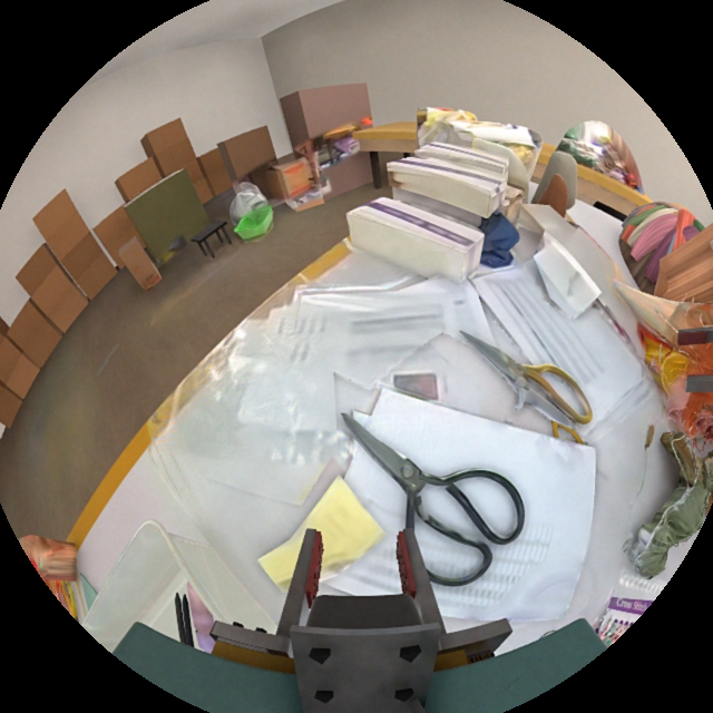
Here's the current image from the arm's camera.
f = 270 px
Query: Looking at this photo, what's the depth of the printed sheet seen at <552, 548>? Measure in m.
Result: About 0.172 metres
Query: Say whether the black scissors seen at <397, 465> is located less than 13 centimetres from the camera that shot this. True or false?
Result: False
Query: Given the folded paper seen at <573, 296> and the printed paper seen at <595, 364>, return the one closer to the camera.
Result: The printed paper
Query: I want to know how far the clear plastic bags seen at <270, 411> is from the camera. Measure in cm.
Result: About 32.1 centimetres
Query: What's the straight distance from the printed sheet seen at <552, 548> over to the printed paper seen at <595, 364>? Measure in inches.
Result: About 10.4 inches
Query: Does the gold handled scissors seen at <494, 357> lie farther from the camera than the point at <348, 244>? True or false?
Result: False
